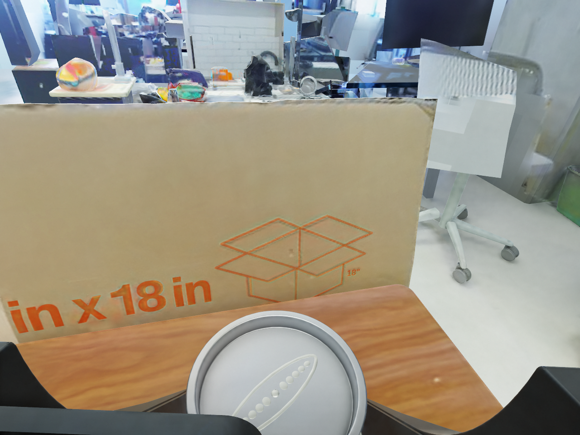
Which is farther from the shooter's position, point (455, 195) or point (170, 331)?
point (455, 195)

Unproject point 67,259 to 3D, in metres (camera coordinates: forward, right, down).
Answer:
(0.257, -0.179, 0.034)

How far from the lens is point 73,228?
25.1 centimetres

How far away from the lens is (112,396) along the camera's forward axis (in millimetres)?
215

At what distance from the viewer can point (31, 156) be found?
226mm

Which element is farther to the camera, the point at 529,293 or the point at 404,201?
the point at 529,293

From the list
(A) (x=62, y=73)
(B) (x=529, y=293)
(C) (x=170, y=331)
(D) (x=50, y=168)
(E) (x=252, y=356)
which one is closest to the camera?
(E) (x=252, y=356)

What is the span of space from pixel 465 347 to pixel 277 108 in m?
1.239

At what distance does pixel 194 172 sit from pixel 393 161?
18.7 cm

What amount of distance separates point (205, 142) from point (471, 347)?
1.278m

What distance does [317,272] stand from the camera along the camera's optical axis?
33.1cm

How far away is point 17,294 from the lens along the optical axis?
25.6 centimetres

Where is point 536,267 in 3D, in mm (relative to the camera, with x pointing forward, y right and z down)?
(1570, 1204, 245)

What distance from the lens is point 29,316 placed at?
0.263m

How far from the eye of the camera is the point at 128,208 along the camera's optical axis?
25.8cm

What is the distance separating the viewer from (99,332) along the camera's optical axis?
0.836 ft

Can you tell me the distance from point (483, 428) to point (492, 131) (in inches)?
52.65

